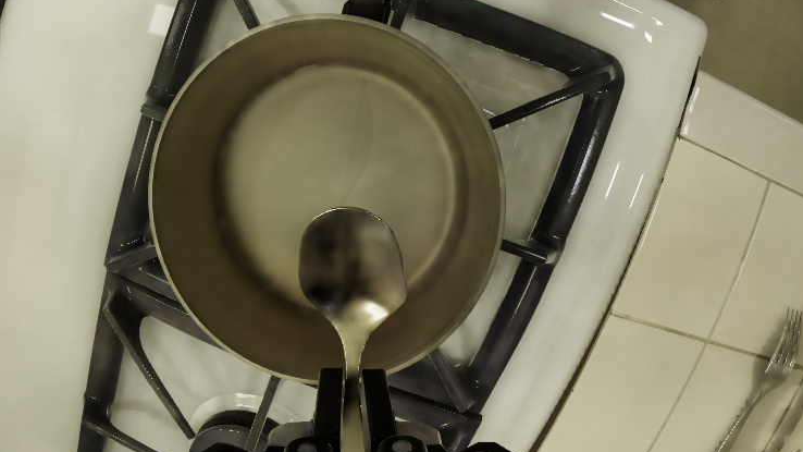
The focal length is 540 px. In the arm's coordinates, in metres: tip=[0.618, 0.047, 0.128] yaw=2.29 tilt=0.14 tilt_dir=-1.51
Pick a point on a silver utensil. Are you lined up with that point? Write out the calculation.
Silver utensil: pixel (778, 377)
Where the gripper would land: (376, 283)
Gap right in the image: about 0.277 m
Gap up in the image: about -0.082 m
Image right, in the arm's axes = (cos(yaw), sin(yaw)) = (cos(2.29), sin(2.29)) = (-0.659, 0.752)
Image up, in the arm's axes = (-sin(yaw), cos(yaw)) = (-0.752, -0.659)
Move = gap right * image right + gap up * image up = 0.277 * (-0.659, 0.752) + (-0.082) * (-0.752, -0.659) = (-0.121, 0.262) m
New position = tip + move = (0.618, 0.047) + (-0.121, 0.262) = (0.497, 0.309) m
Length of the move = sqrt((-0.121)^2 + 0.262^2) = 0.289 m
Lined up (within 0.02 m)? 0.289 >= 0.02, so no
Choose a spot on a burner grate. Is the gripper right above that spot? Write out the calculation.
Burner grate: pixel (480, 25)
Where the gripper would land: (376, 283)
Gap right in the image: about 0.056 m
Gap up in the image: about 0.137 m
Image right, in the arm's axes = (cos(yaw), sin(yaw)) = (cos(2.29), sin(2.29)) = (-0.659, 0.752)
Image up, in the arm's axes = (-sin(yaw), cos(yaw)) = (-0.752, -0.659)
Move = gap right * image right + gap up * image up = 0.056 * (-0.659, 0.752) + 0.137 * (-0.752, -0.659) = (-0.140, -0.048) m
New position = tip + move = (0.618, 0.047) + (-0.140, -0.048) = (0.478, -0.001) m
Length of the move = sqrt((-0.140)^2 + (-0.048)^2) = 0.148 m
Lined up (within 0.02 m)? 0.148 >= 0.02, so no
